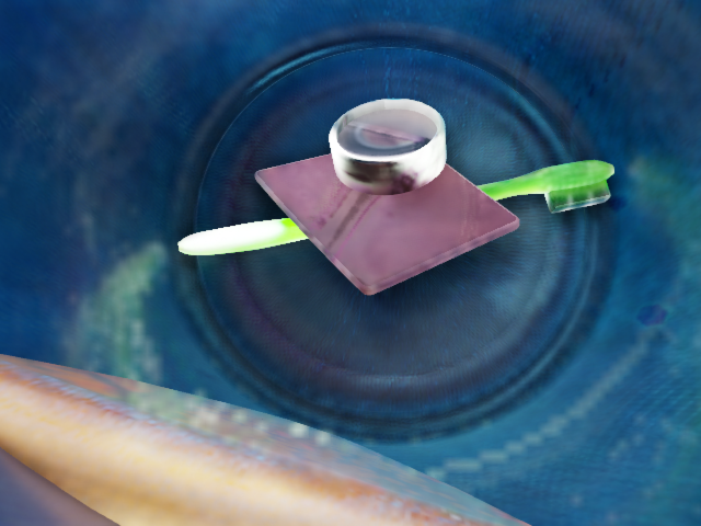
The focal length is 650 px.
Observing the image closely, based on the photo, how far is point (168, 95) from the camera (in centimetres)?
26.8

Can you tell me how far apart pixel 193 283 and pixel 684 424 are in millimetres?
197

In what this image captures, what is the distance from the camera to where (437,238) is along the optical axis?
0.805 ft

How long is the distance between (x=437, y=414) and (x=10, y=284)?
0.165 m

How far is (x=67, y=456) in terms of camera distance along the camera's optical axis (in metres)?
0.107

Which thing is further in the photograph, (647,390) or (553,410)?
(553,410)

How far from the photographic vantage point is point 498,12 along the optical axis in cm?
28.4

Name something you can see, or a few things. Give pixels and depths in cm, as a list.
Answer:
- white ring (404, 145): 26.5 cm
- green toothbrush (574, 179): 26.3 cm

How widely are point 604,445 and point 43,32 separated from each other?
0.200 metres

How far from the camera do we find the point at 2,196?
17.6cm

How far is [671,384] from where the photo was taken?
17.4 centimetres

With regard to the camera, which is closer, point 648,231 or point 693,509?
point 693,509

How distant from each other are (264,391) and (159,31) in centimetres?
14.6

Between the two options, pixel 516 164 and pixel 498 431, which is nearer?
pixel 498 431

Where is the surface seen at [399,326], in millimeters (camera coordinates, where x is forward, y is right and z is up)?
(273, 20, -26)

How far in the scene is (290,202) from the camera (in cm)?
27.2

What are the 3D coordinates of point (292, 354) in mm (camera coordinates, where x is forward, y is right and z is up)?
(268, -24, -37)

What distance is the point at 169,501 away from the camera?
0.345ft
